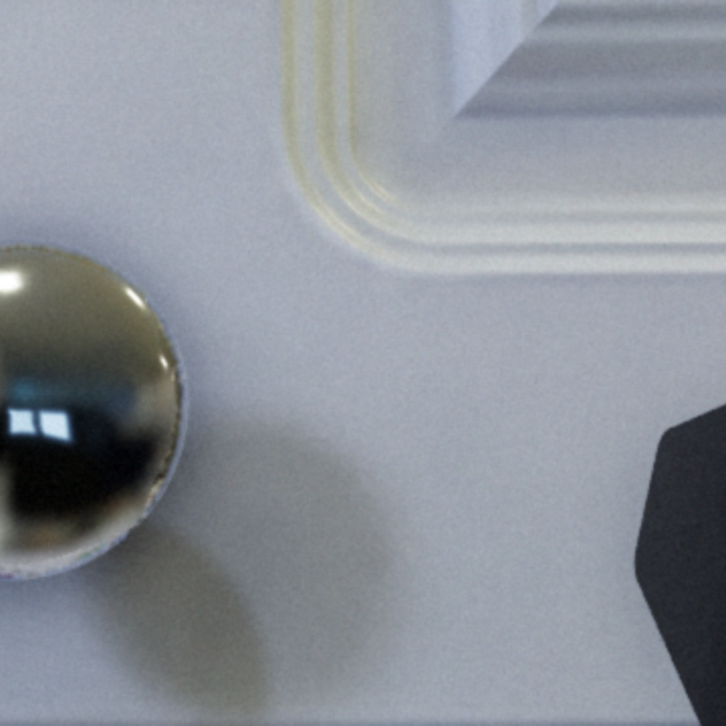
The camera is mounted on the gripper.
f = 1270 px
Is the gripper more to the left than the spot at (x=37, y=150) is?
No.
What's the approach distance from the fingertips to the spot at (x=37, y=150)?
About 0.060 m.
